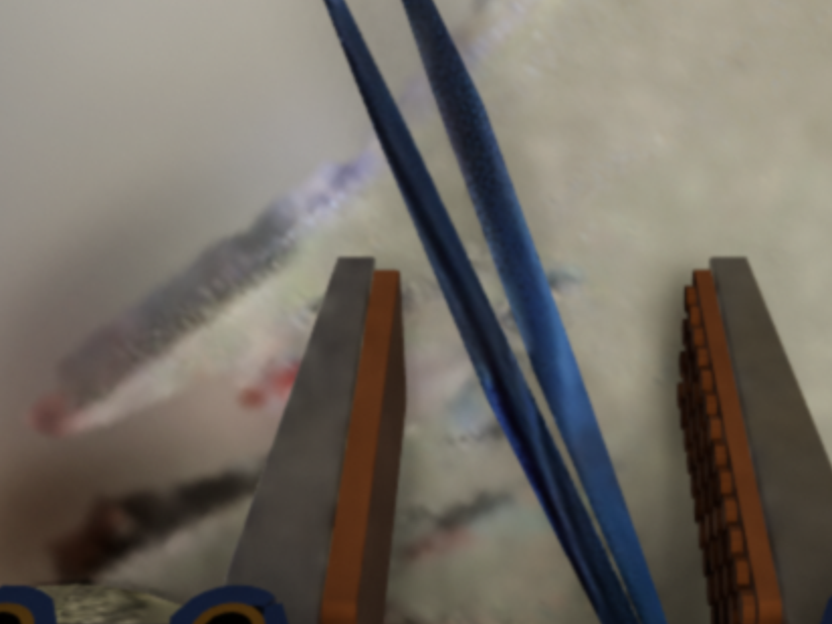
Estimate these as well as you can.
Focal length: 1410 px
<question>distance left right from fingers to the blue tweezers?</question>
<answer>left: 0.6 centimeters</answer>
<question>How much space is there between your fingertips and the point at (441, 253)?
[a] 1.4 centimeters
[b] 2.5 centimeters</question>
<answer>b</answer>
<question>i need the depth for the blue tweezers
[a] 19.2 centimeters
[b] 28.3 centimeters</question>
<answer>a</answer>
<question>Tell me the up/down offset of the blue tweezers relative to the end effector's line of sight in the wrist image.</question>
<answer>down: 1.6 centimeters</answer>
